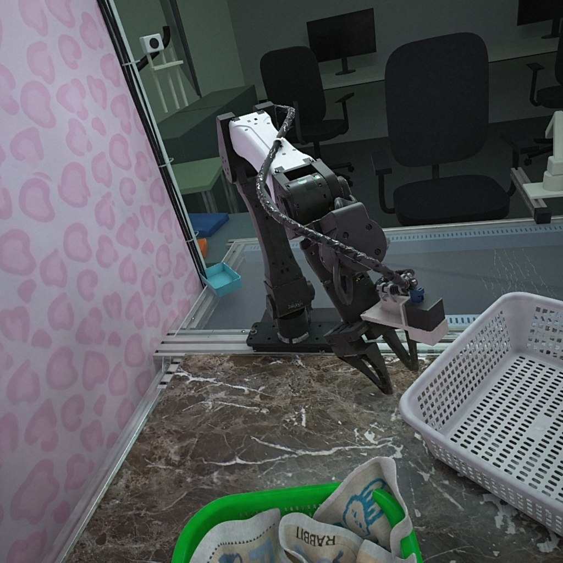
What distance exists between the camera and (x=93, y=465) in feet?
2.588

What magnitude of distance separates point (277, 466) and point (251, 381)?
0.650 feet

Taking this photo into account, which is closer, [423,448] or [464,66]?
[423,448]

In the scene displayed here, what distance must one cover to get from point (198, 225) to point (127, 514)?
4.159 feet

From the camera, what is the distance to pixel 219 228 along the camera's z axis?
1.784 m

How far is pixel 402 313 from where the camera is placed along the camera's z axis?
1.525ft

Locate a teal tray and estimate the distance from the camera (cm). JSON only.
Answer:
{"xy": [226, 275], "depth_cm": 120.6}

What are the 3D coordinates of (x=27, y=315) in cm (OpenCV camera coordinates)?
(-38.9, 5.2, 67.4)

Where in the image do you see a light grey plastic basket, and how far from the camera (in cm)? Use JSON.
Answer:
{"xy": [520, 315], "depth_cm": 75.1}

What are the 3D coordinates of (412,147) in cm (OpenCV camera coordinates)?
(63.9, -65.5, 215.0)

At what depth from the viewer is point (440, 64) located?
78.43 inches

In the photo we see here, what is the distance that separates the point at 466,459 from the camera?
1.682 ft

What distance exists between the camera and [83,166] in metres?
0.805

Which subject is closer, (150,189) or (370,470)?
(370,470)

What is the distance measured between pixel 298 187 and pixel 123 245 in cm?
52.2

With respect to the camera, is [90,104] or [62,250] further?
[90,104]

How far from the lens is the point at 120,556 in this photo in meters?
0.604

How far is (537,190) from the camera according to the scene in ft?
3.919

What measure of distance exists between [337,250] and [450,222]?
1627mm
